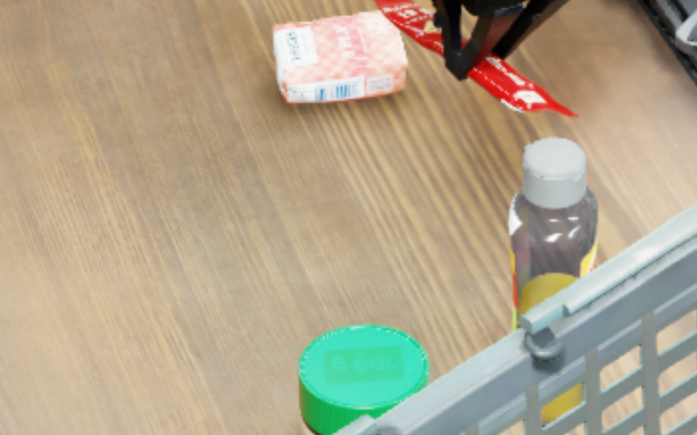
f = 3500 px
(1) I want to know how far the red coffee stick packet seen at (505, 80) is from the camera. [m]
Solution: Approx. 1.88 m
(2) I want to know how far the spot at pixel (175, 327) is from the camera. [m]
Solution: Approx. 1.94 m
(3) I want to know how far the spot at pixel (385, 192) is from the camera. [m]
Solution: Approx. 2.03 m
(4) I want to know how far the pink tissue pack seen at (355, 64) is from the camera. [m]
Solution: Approx. 2.08 m
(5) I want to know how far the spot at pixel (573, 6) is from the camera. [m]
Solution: Approx. 2.17 m
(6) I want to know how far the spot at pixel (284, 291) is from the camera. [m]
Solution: Approx. 1.96 m
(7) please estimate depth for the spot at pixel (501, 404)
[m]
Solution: Approx. 1.49 m
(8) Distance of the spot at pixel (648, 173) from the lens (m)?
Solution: Approx. 2.04 m
